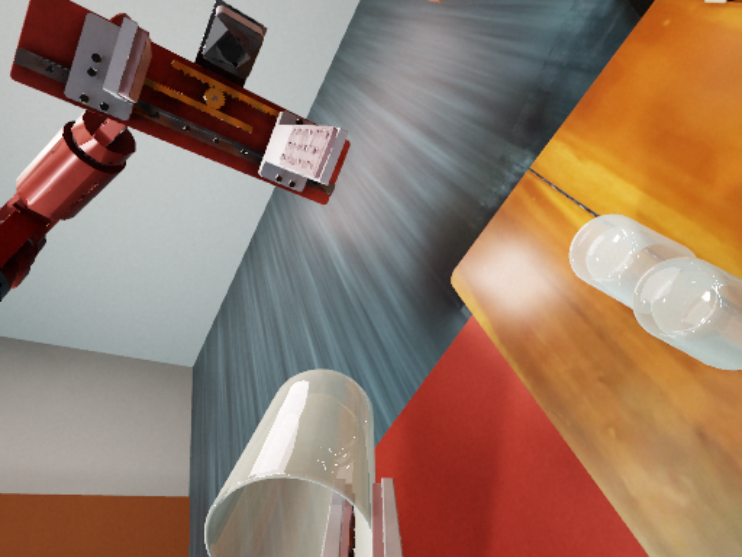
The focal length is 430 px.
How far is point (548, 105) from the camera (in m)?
0.999
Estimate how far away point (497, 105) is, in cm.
115.2
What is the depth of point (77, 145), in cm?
40.4
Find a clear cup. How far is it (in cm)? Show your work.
Pixel: (709, 311)
Edge pixels: (678, 347), (718, 267)
Apparent size = √((718 - 678)² + (347 - 267)²) = 89 px
Actual size ≈ 4.3 cm
Distance from the camera = focal length × actual size / apparent size = 430 × 4.3 / 89 = 20.8 cm
